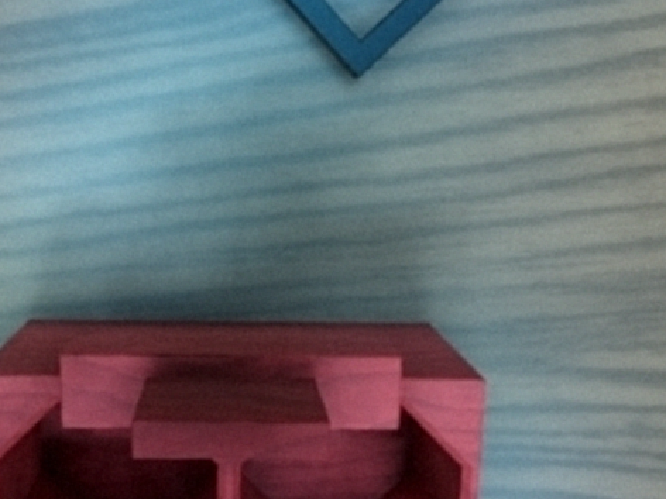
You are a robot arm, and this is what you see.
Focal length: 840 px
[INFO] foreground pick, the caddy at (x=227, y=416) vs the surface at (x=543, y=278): caddy at (x=227, y=416)
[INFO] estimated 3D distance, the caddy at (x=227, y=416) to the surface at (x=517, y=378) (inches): 4.6
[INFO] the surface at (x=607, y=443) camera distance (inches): 9.0
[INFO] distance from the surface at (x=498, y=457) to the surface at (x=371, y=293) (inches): 2.2
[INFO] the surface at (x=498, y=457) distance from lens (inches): 8.9
